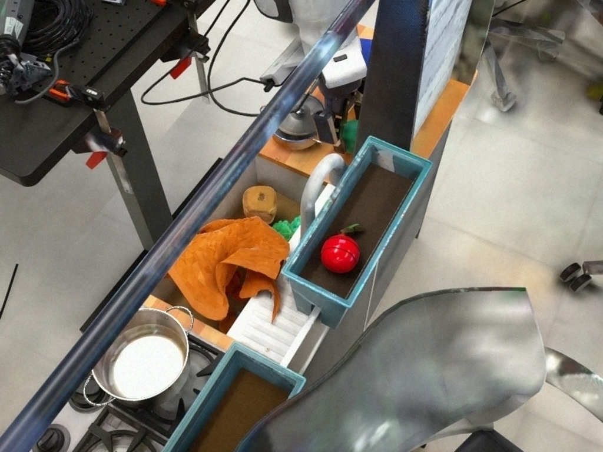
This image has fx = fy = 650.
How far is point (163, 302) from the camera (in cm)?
100.2
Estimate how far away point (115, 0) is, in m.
1.160
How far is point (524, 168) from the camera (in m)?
1.875
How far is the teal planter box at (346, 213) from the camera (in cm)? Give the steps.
True span ≈ 26.8 cm
Edges: (295, 304), (387, 142)
Span in the image = sqrt((387 - 295)^2 + (304 - 142)^2) = 186 px
Depth = focal length * true span / span in the image = 650 * 26.8 / 186 = 93.7 cm
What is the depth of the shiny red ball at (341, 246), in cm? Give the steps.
True span ≈ 4.6 cm
Edges: (325, 242), (359, 251)
Span in the image = sqrt((359 - 325)^2 + (251 - 242)^2) = 35 px
Depth = focal length * true span / span in the image = 650 * 4.6 / 35 = 85.4 cm
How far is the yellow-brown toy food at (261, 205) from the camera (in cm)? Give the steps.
True span ≈ 5.8 cm
Edges: (243, 205), (276, 205)
Span in the image = 276 - 243 = 33 px
Depth = focal length * true span / span in the image = 650 * 5.8 / 33 = 114.2 cm
